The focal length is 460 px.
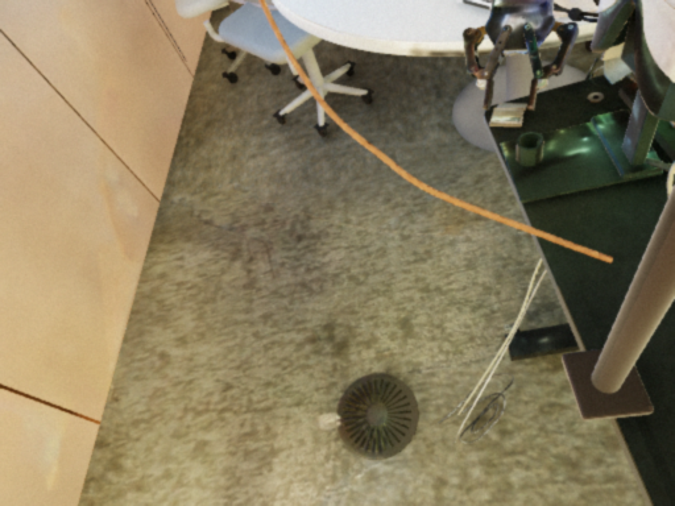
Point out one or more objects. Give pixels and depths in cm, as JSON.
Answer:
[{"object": "dark green plate", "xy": [539, 160], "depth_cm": 56.4}]

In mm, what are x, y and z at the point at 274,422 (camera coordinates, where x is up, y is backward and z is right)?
(-464, -1256, -171)

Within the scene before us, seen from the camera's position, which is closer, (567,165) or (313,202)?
(567,165)

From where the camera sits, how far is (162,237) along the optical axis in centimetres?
181.3

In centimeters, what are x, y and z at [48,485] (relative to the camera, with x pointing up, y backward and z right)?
(-61.3, -120.8, -76.2)

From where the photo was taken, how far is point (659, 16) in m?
0.380

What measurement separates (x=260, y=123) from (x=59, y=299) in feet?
3.637

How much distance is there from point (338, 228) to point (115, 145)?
909mm

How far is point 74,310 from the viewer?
1.398 m

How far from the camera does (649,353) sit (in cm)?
41.8

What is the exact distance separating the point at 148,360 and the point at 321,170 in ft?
2.978

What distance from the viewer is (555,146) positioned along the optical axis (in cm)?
57.4

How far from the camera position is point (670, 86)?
401mm

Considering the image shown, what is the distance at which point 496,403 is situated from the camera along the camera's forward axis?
111.3cm

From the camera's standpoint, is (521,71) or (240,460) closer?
(240,460)

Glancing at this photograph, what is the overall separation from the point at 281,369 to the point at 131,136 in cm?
115.0

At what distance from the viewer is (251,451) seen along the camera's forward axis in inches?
48.45

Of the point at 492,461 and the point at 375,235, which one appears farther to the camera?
the point at 375,235
